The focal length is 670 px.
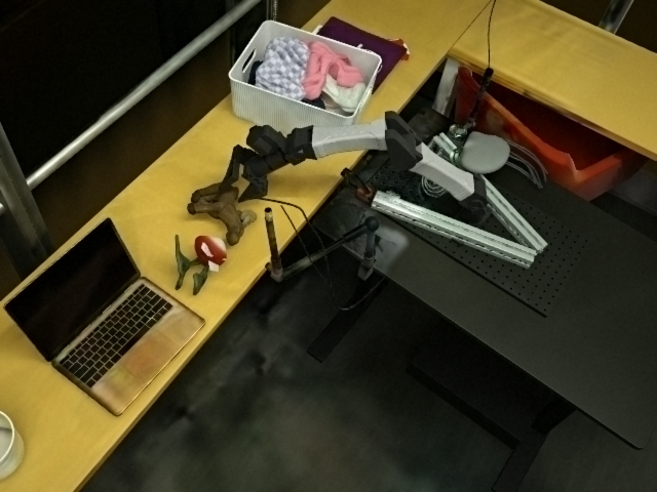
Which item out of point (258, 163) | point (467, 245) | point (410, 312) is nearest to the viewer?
point (258, 163)

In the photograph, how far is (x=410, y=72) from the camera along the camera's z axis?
2.23 meters

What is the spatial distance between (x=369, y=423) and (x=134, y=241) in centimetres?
106.6

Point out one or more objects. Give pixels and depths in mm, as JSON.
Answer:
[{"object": "laptop", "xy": [139, 355], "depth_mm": 1582}, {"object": "red plush vegetable", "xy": [214, 245], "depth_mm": 1695}, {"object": "brown plush toy", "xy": [225, 214], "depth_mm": 1764}, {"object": "pink cloth", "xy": [323, 60], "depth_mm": 1985}, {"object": "light grey rounded paddle", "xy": [476, 156], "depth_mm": 1902}]

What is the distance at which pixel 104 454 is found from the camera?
4.793 ft

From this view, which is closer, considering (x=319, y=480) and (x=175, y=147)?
(x=175, y=147)

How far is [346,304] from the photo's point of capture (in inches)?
99.99

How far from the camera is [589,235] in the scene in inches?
75.74

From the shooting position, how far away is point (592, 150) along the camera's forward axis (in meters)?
2.52

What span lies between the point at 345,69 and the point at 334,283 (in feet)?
2.95

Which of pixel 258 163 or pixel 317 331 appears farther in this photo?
pixel 317 331

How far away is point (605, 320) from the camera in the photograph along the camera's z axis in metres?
1.77

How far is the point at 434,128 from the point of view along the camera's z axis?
81.95 inches

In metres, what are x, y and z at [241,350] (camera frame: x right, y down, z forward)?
(-0.314, 0.377, 2.435)

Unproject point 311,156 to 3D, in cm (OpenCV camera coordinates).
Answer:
(-4.2, -22.1, 165.4)

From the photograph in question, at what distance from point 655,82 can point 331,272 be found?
1.34 meters

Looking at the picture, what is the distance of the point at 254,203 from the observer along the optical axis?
6.139ft

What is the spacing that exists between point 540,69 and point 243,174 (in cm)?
119.0
